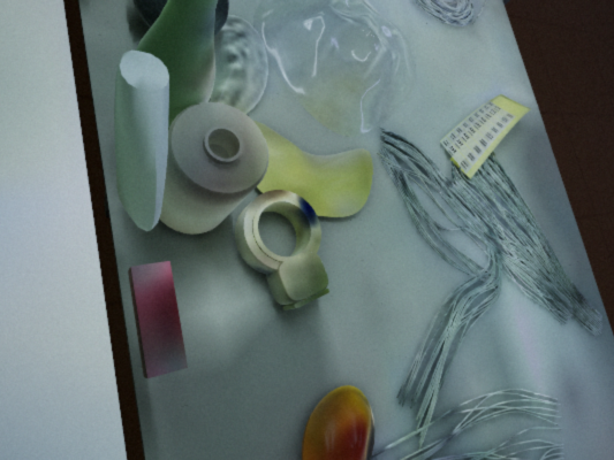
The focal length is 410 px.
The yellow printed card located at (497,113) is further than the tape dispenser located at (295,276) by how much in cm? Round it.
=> around 28cm
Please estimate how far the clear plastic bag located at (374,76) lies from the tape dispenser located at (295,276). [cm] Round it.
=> around 34cm
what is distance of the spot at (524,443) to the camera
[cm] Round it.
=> around 63cm
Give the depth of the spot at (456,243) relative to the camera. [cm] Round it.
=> around 67cm
